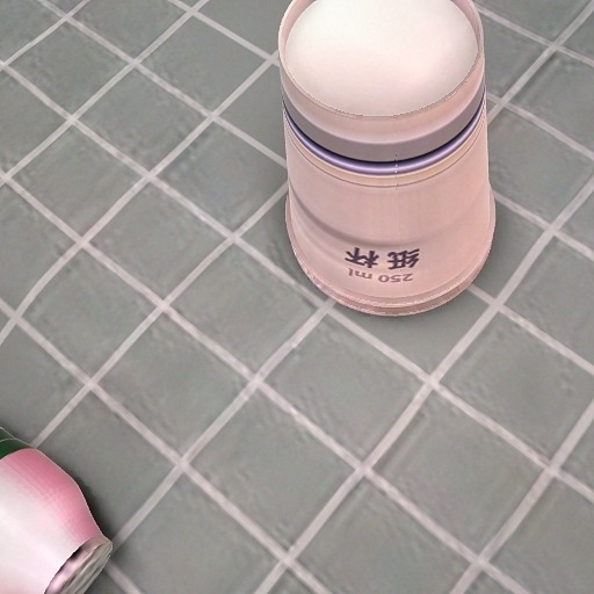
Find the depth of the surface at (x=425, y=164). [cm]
16.6 centimeters.
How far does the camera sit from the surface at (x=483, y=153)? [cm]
18.4 centimeters.
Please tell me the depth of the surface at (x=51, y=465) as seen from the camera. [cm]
18.8 centimeters.
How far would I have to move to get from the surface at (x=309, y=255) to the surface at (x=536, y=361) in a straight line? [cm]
8.6 centimeters.
